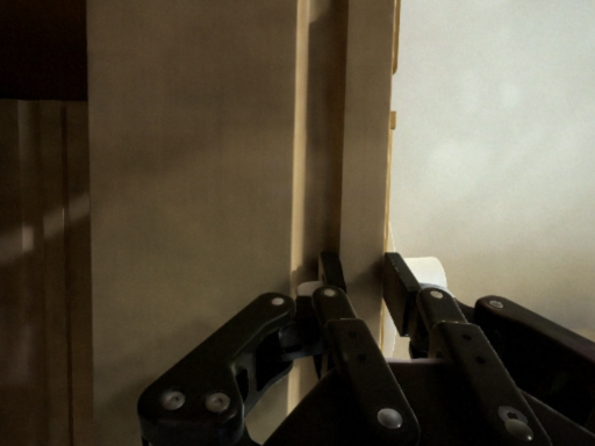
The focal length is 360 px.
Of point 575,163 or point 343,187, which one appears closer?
point 343,187

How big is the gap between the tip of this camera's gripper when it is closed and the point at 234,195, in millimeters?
69

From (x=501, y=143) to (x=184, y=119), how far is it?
1.19m

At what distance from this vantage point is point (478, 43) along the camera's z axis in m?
1.09

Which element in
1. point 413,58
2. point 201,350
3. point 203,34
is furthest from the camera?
point 413,58

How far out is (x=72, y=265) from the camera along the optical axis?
0.38 meters

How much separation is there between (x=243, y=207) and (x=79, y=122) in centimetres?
30.2

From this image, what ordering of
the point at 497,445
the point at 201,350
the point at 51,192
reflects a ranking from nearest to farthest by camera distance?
the point at 497,445, the point at 201,350, the point at 51,192

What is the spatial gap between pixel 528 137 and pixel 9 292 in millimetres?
1299

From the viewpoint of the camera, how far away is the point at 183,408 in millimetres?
79

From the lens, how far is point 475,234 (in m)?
1.14

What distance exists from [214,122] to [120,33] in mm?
56

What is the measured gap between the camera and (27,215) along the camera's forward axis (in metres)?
0.38

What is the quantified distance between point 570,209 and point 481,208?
27.9cm

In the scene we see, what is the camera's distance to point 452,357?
9.2 cm

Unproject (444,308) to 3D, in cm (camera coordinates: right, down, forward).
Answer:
(4.8, 2.8, 11.8)

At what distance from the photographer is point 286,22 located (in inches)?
6.31

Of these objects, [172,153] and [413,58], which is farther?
[413,58]

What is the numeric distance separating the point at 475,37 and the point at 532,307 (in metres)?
0.86

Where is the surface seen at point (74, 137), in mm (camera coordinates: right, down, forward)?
(-229, -88, 373)

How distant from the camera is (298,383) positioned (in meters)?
0.18

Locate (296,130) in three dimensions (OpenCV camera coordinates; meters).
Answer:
(0.000, -0.042, 0.165)

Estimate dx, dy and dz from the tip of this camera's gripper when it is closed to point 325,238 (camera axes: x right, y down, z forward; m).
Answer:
(-0.016, -0.015, 0.001)

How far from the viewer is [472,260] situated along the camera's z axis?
1.15 meters

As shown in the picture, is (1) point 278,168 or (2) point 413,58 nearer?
(1) point 278,168

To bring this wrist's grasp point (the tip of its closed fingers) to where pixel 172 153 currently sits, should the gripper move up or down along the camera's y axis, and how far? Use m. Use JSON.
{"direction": "up", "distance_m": 0.054}

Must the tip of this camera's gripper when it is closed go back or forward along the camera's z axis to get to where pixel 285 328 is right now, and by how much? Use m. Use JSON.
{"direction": "back", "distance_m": 0.056}
